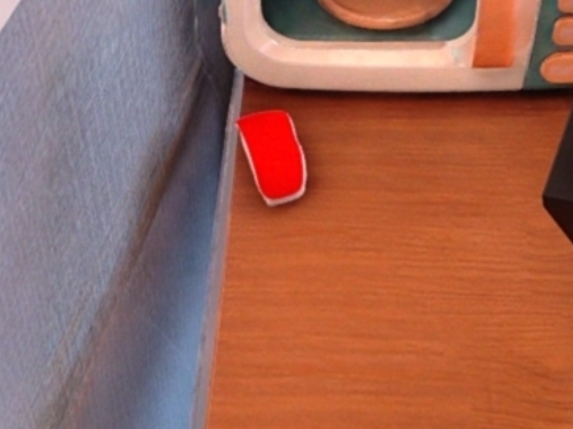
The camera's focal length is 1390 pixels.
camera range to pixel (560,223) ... 59.7 centimeters.
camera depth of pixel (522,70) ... 78.7 centimeters.
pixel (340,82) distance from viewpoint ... 79.6 centimeters.
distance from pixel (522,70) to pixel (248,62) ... 15.2 centimeters.
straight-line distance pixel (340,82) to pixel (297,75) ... 2.5 centimeters.
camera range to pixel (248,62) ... 79.1 centimeters.
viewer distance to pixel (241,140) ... 77.3 centimeters.
